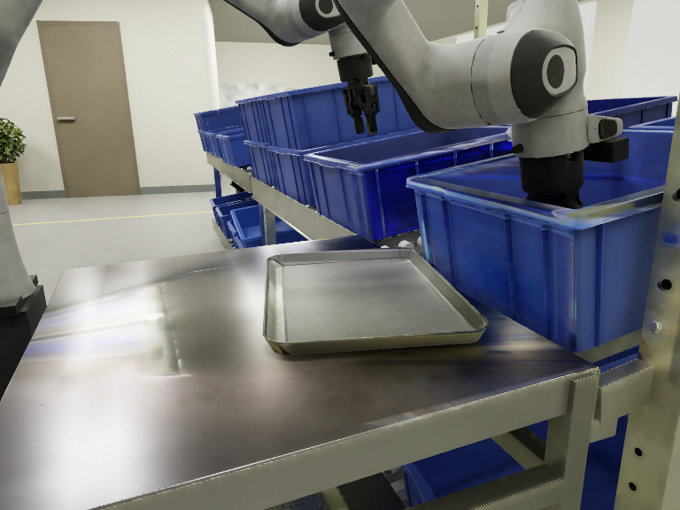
- the grey tray at [394, 304] distance from lens: 27.0in
- the point at [40, 408] depth value: 18.1in
- distance from camera to the point at [64, 343]: 23.3in
- d_depth(the point at [336, 289], the point at [544, 158]): 5.6in
- the point at [637, 184] depth estimate: 36.8in
- lens-to-point at [571, 337] distance: 22.2in
- dist the grey tray at [394, 304] to the point at [571, 337]: 8.8in
